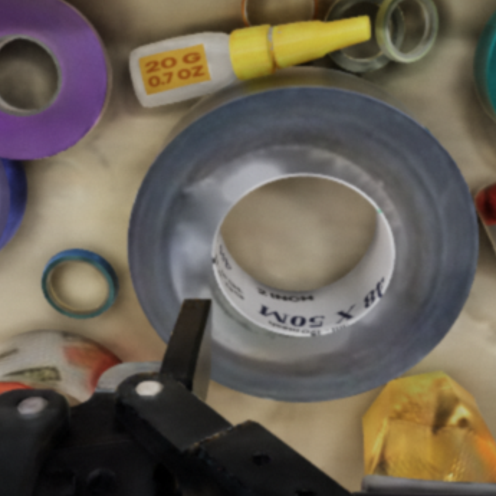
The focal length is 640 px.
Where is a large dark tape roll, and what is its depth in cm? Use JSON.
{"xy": [424, 285], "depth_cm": 28.2}
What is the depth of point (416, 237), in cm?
27.4
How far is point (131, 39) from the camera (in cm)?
29.3
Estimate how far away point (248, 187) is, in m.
0.266
